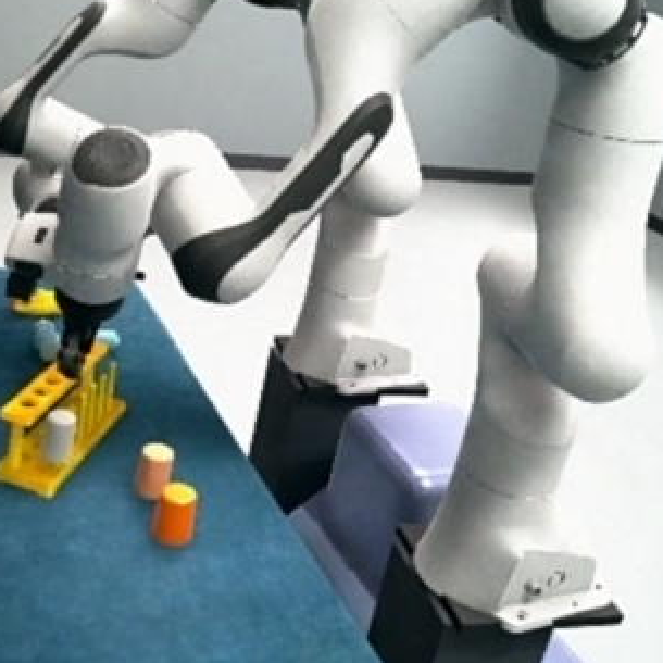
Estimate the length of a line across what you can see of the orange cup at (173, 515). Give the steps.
Real size ≈ 6.7 cm
Opposite edges: (168, 545), (180, 484)
Apparent size = sqrt((180 - 168)^2 + (545 - 484)^2) = 62 px
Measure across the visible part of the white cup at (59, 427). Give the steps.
Real size ≈ 6.3 cm
Opposite edges: (54, 462), (62, 408)
Apparent size = sqrt((62 - 54)^2 + (462 - 408)^2) = 55 px
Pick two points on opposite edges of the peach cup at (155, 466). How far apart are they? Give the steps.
Real size ≈ 6.7 cm
Opposite edges: (147, 499), (161, 443)
Apparent size = sqrt((161 - 147)^2 + (499 - 443)^2) = 58 px
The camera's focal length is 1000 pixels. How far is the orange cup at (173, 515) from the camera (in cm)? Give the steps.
Depth = focal length * real size / apparent size = 1000 * 6.7 / 62 = 108.1 cm
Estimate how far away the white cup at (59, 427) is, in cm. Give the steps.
Depth = focal length * real size / apparent size = 1000 * 6.3 / 55 = 114.5 cm
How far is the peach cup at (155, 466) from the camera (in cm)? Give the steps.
Depth = focal length * real size / apparent size = 1000 * 6.7 / 58 = 115.5 cm
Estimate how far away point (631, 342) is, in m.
0.908
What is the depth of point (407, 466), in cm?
130.3
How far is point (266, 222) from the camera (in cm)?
90.6
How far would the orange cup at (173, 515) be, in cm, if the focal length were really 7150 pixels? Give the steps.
Depth = focal length * real size / apparent size = 7150 * 6.7 / 62 = 772.7 cm
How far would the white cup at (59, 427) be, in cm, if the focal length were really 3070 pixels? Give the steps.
Depth = focal length * real size / apparent size = 3070 * 6.3 / 55 = 351.7 cm
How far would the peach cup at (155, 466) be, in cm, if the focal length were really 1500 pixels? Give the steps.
Depth = focal length * real size / apparent size = 1500 * 6.7 / 58 = 173.3 cm
